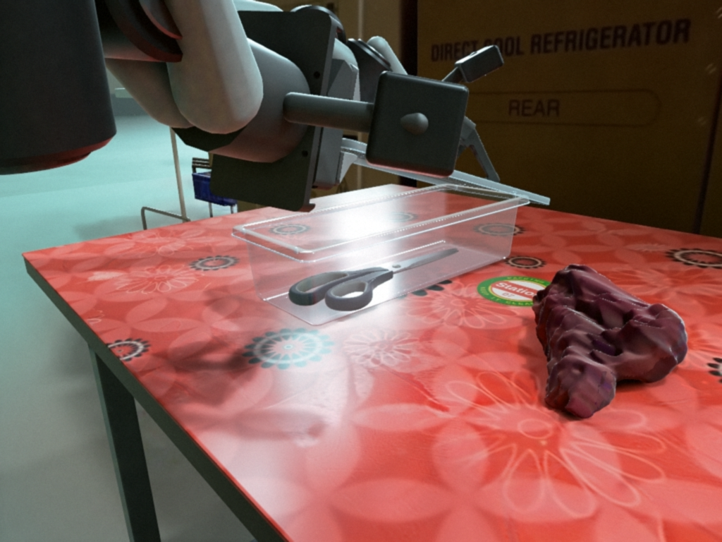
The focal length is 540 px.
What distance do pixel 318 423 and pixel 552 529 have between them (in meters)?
0.132

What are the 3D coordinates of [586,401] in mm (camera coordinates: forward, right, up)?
(303, 125, -72)

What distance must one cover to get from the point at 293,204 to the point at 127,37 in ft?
0.399

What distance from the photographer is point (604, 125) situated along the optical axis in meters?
0.943

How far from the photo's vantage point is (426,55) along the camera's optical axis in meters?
1.207

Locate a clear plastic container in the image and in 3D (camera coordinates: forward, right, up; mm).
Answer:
[366, 267], at (435, 4, 3)

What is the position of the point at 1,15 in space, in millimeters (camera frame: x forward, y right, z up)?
(143, -94, 67)

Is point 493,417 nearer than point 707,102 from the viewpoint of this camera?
Yes

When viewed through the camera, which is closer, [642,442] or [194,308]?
[642,442]

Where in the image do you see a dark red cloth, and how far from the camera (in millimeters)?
(613,348), 328 millimeters

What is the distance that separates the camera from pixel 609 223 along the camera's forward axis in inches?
27.72

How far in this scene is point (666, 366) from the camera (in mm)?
328

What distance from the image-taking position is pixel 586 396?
0.992 feet

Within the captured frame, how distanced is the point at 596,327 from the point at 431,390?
10.9 centimetres

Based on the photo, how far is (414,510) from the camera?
0.241 metres

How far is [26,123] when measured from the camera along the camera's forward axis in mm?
154

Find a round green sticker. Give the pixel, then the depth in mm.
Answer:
(519, 295), 478 mm

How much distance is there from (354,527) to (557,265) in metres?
0.394

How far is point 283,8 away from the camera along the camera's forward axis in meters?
1.561

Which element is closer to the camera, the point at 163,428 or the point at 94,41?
the point at 94,41
